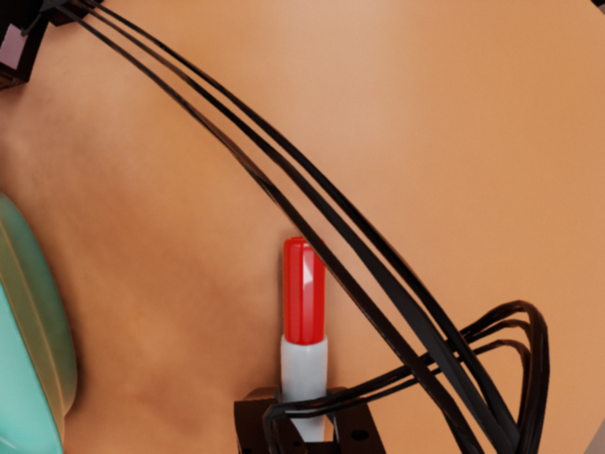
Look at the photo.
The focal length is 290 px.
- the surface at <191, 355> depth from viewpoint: 11cm
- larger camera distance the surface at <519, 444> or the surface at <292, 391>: the surface at <292, 391>
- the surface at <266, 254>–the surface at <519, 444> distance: 10cm
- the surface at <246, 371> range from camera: 11cm
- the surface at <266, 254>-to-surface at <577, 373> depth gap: 4cm
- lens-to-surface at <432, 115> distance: 11cm
